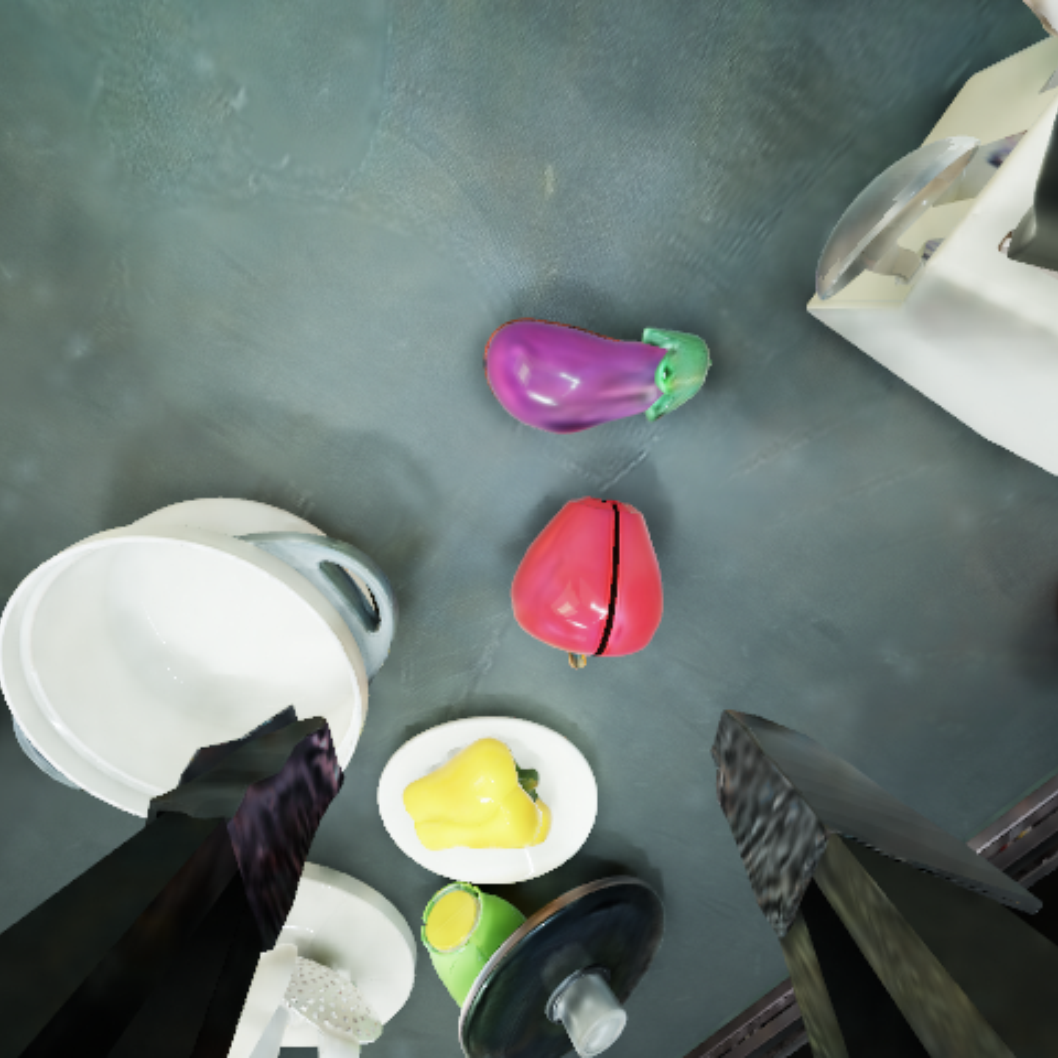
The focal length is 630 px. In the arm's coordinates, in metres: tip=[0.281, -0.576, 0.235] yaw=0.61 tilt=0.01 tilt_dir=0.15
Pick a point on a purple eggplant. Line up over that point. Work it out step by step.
Purple eggplant: at (580, 373)
Where the gripper would land: (528, 472)
Error right in the image ≈ 0.016 m
Error up in the image ≈ 0.042 m
Image right, in the arm's axes = (cos(yaw), sin(yaw)) = (cos(0.61), sin(0.61)) = (0.820, 0.573)
Image up, in the arm's axes = (-sin(yaw), cos(yaw)) = (-0.573, 0.820)
Move = error right × image right + error up × image up = 0.016 × (0.820, 0.573) + 0.042 × (-0.573, 0.820) = (-0.011, 0.044) m
Target = tip + move = (0.281, -0.576) + (-0.011, 0.044) = (0.270, -0.532) m
Length of the move = √((-0.011)² + 0.044²) = 0.045 m
Lined up to begin with (within 0.02 m)? 0.045 ≥ 0.02, so no
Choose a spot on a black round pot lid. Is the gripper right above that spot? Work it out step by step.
Black round pot lid: at (600, 946)
Where the gripper would land: (528, 472)
Error right in the image ≈ 0.033 m
Error up in the image ≈ -0.222 m
Image right, in the arm's axes = (cos(yaw), sin(yaw)) = (cos(0.61), sin(0.61)) = (0.820, 0.573)
Image up, in the arm's axes = (-sin(yaw), cos(yaw)) = (-0.573, 0.820)
Move = error right × image right + error up × image up = 0.033 × (0.820, 0.573) + (-0.222) × (-0.573, 0.820) = (0.154, -0.163) m
Target = tip + move = (0.281, -0.576) + (0.154, -0.163) = (0.435, -0.739) m
Length of the move = √(0.154² + (-0.163)²) = 0.224 m
Lined up (within 0.02 m)? 0.224 ≥ 0.02, so no
